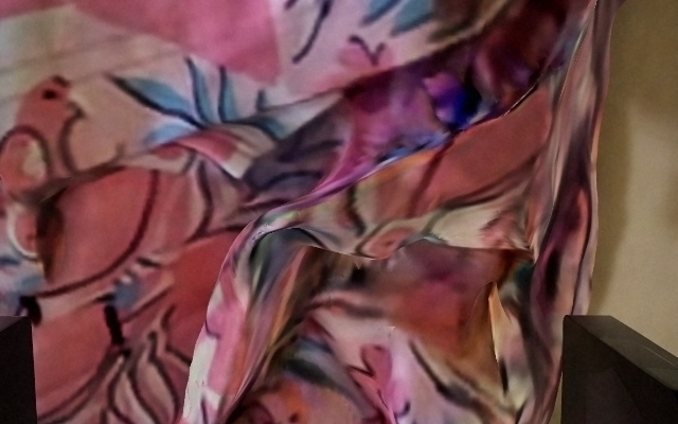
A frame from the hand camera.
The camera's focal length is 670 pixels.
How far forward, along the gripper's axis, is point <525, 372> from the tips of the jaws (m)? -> 0.023
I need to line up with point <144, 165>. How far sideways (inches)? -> left by 1.4
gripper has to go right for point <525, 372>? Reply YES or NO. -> YES
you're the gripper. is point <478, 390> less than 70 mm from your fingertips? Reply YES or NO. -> YES
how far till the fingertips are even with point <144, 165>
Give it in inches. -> 1.1
